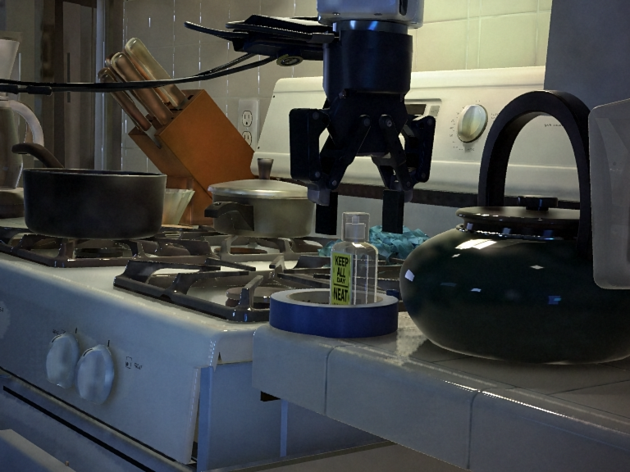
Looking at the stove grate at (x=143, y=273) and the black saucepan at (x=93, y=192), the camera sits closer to the stove grate.
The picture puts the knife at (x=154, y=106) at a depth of 173.5 centimetres.
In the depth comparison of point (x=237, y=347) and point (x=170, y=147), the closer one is point (x=237, y=347).
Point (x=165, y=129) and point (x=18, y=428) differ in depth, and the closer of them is point (x=18, y=428).
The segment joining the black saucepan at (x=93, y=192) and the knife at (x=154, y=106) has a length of 42.5 centimetres.
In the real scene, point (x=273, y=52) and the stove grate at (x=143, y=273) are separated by 32.2 centimetres, point to point.
